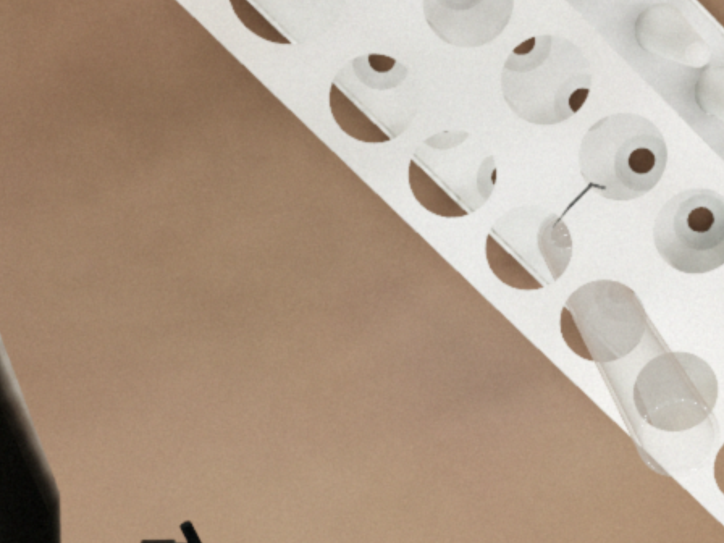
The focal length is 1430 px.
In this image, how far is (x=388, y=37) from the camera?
14.49 inches

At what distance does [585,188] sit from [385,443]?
16.1cm

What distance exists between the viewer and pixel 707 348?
15.18 inches

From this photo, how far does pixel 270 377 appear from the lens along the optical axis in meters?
0.498

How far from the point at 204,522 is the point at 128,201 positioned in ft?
0.393

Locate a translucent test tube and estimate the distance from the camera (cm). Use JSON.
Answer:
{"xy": [653, 420], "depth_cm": 33.4}

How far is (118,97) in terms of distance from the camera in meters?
0.475

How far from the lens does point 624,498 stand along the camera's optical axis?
50.4 cm

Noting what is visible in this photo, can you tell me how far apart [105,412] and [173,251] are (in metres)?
0.064

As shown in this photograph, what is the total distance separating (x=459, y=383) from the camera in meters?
0.496

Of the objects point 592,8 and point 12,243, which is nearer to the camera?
point 592,8

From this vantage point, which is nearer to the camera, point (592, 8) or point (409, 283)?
point (592, 8)

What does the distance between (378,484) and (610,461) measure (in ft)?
0.268

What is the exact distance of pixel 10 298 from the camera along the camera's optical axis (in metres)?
0.495

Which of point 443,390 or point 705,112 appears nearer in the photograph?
point 705,112

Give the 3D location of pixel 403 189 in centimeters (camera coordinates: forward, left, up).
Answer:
(37.8, -1.1, 2.2)

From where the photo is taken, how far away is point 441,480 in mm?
506

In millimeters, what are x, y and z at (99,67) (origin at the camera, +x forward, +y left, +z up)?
(472, 86, 67)
